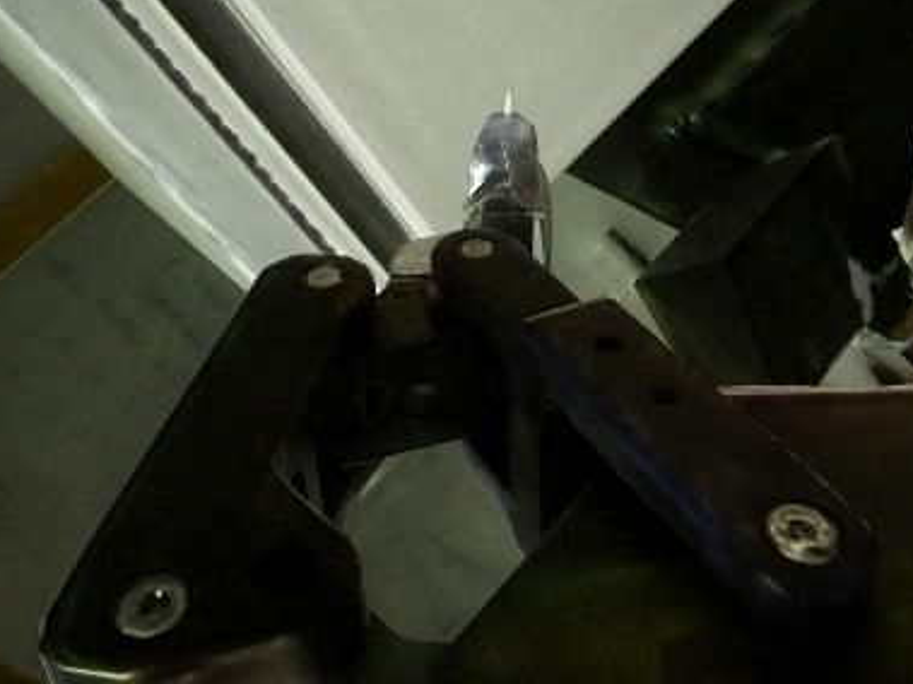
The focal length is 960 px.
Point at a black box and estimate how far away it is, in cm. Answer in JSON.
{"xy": [755, 275], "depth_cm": 86.9}
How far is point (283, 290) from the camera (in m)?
0.112
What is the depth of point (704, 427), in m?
0.084
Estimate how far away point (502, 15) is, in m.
0.421
